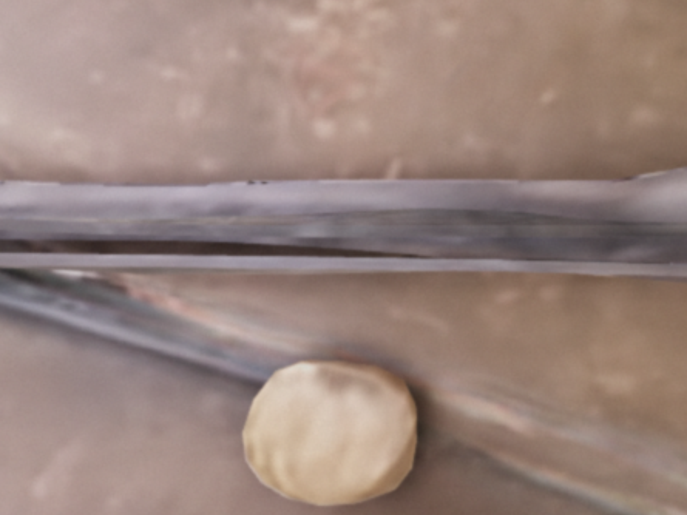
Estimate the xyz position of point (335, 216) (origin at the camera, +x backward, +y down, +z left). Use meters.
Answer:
(-0.128, -0.012, 0.002)

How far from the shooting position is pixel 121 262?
12.2cm

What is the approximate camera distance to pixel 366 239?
5.67 inches

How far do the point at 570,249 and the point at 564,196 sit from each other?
0.067 ft

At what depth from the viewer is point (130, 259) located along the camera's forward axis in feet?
0.400

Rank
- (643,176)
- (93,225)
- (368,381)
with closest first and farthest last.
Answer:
1. (643,176)
2. (93,225)
3. (368,381)

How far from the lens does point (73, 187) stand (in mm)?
146

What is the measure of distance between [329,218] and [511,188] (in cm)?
4.9

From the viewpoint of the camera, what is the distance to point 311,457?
143 millimetres

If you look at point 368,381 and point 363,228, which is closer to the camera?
point 363,228

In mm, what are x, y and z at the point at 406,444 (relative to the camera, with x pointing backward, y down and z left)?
(-147, 58, -20)

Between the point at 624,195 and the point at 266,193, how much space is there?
0.098 meters

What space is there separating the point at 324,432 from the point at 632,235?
10.1 cm

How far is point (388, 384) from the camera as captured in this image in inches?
5.72

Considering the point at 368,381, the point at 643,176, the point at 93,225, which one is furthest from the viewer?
the point at 368,381

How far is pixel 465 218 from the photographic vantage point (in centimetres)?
12.0

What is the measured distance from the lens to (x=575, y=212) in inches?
4.52

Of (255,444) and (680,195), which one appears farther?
(255,444)

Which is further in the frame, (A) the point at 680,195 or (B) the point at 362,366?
(B) the point at 362,366

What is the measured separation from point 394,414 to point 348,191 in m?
0.068

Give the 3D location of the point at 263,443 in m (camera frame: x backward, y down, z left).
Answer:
(-0.144, 0.056, 0.024)

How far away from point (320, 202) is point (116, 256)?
0.189ft

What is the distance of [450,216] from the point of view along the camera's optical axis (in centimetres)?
12.2
